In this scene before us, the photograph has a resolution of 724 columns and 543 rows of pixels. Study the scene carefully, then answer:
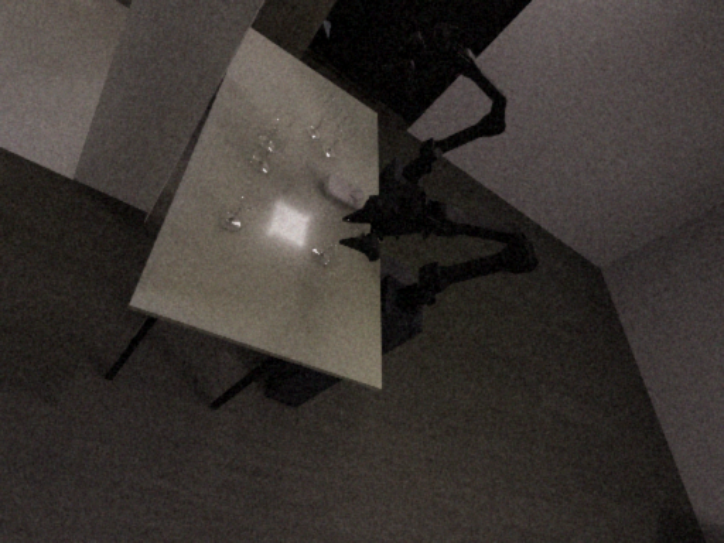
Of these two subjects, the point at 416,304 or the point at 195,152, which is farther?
the point at 416,304

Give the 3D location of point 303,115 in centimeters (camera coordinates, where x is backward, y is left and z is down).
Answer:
(-153.9, 19.7, -52.3)

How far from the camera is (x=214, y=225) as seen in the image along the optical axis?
1.072 m

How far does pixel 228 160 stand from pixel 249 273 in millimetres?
343

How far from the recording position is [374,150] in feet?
5.618

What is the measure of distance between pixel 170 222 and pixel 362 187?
70.5 centimetres

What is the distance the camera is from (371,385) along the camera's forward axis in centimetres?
112.0

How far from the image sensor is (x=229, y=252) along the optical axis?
41.73 inches

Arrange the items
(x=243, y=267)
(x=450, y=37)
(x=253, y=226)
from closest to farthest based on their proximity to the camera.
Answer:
(x=243, y=267) → (x=253, y=226) → (x=450, y=37)

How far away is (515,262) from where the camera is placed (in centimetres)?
115.5

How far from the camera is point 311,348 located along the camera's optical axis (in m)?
1.065

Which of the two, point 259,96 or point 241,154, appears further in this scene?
point 259,96

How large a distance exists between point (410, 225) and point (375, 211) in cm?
9.7

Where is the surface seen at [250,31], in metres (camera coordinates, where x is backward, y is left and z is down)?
(-1.603, 0.387, -0.836)

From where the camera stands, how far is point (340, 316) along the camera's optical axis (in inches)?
46.20

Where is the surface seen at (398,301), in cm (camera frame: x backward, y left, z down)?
(-133.9, -10.5, 8.9)

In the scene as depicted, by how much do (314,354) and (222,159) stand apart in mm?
564

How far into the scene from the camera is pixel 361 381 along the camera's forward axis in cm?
110.7

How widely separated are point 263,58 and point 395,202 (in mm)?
690

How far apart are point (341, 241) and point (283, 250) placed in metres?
0.156

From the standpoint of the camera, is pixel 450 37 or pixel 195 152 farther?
pixel 450 37

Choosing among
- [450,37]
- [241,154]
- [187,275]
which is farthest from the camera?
[450,37]

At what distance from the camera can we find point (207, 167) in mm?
1151
